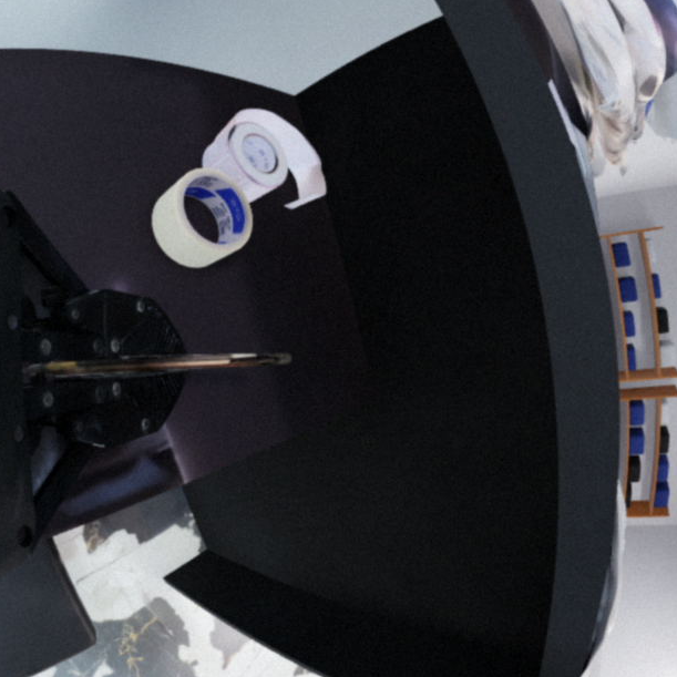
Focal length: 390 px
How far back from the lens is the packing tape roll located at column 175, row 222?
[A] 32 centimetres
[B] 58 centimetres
[A]

